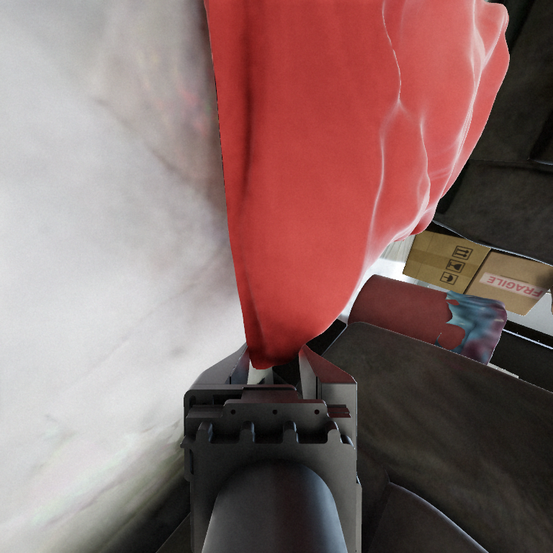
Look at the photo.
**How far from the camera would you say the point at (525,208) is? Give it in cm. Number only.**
56.6

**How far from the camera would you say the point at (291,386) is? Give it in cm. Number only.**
11.6

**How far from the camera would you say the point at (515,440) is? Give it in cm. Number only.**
26.4

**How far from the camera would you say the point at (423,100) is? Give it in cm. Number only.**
14.5

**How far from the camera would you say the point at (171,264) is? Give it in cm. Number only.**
17.8

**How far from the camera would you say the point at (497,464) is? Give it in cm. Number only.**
24.4

